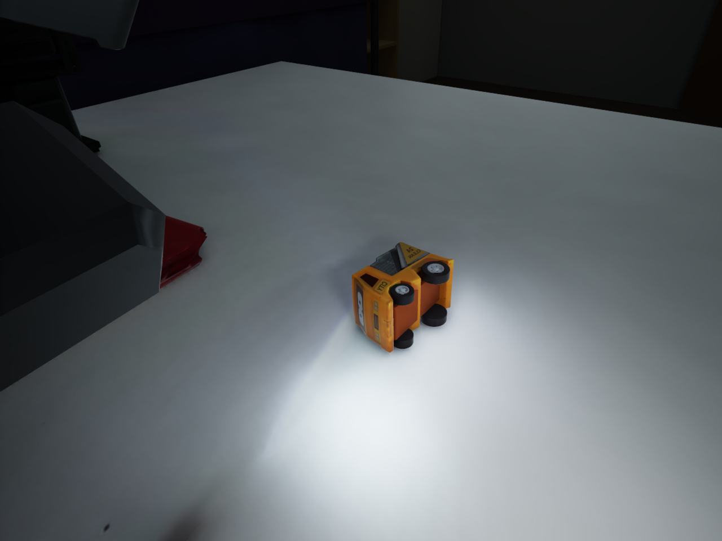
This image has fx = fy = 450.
(1) Camera distance of the surface at (89, 96)?
[A] 10.9 inches [B] 22.4 inches
Solution: [B] 22.4 inches
(2) I'd like the distance from the camera to the surface at (636, 415).
[A] 6.5 inches [B] 11.9 inches [C] 3.5 inches
Solution: [A] 6.5 inches
(3) distance from the surface at (482, 198) to the surface at (455, 94)?
[A] 15.2 inches [B] 10.9 inches [C] 7.8 inches
Solution: [B] 10.9 inches
(4) From the camera's point of view, which is nearer: the surface at (273, 147) or the surface at (10, 316)?
[A] the surface at (273, 147) [B] the surface at (10, 316)
Solution: [B] the surface at (10, 316)
(5) Distance of the surface at (482, 198) from the lens?
[A] 21.1 inches [B] 12.3 inches
Solution: [B] 12.3 inches
(6) Depth reading at the surface at (652, 378)?
[A] 7.0 inches [B] 5.0 inches [C] 10.0 inches [D] 3.5 inches
Solution: [A] 7.0 inches
